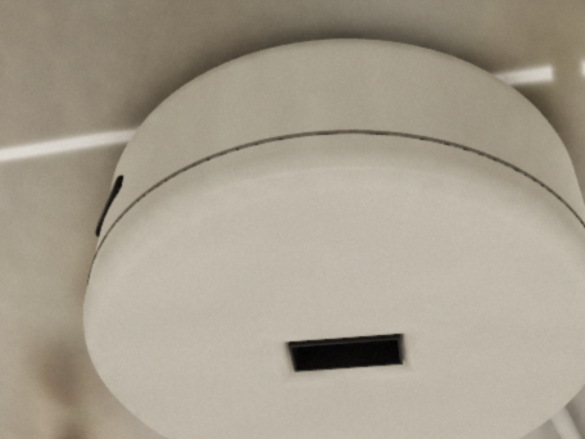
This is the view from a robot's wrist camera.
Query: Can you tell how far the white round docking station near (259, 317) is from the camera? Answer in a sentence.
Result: I'd say 98 mm.
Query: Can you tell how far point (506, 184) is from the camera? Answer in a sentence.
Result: I'd say 85 mm.
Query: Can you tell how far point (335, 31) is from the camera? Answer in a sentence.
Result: I'd say 98 mm.
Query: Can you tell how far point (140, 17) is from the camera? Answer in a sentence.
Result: I'd say 97 mm.
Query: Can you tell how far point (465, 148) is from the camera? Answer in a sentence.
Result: I'd say 86 mm.
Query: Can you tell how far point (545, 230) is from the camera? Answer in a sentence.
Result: I'd say 87 mm.
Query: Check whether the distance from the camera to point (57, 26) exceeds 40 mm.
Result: yes
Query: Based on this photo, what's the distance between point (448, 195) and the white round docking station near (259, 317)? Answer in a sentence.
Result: That's roughly 26 mm.
